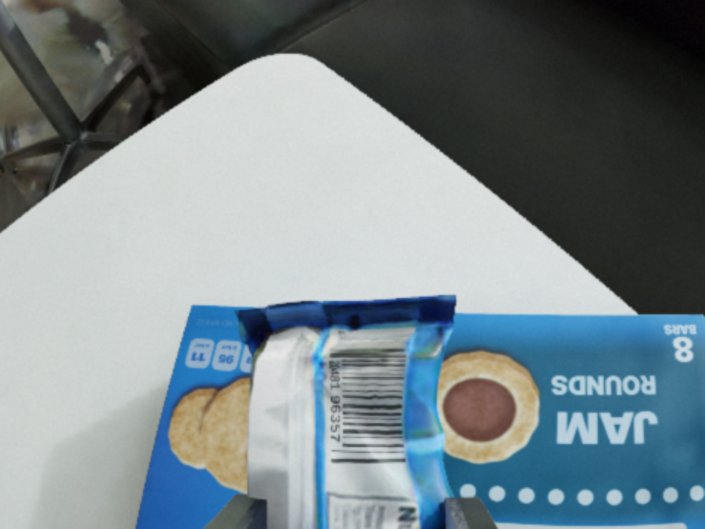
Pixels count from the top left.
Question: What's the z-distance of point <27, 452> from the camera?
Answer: 25.0cm, roughly.

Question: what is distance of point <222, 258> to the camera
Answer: Approximately 29.1cm.

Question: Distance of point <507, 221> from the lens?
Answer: I'd estimate 27.1cm.

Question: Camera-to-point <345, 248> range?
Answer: Point <345, 248> sits about 28.0cm away.

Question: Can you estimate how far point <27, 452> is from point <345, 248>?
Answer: About 19.0cm apart.

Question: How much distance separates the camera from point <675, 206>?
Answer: About 54.3cm.

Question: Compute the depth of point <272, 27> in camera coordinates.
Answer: About 85.4cm.

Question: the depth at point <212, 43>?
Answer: It's roughly 87.6cm from the lens.

